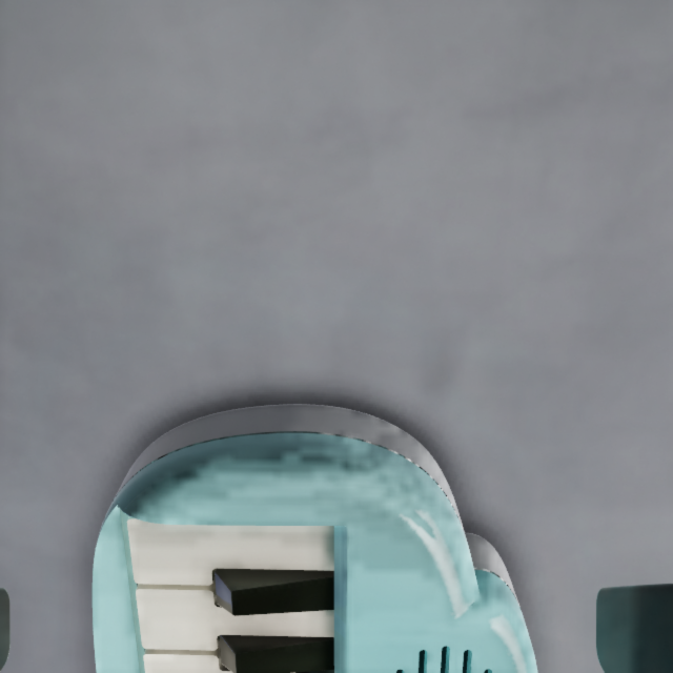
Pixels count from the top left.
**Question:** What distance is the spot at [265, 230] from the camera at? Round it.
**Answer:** 14 centimetres.

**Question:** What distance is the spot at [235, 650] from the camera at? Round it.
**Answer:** 14 centimetres.

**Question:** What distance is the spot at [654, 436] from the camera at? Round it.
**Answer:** 15 centimetres.

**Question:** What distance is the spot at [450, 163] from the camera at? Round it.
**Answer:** 13 centimetres.

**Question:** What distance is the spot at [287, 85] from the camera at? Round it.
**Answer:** 13 centimetres.

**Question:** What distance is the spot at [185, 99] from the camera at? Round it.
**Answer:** 13 centimetres.

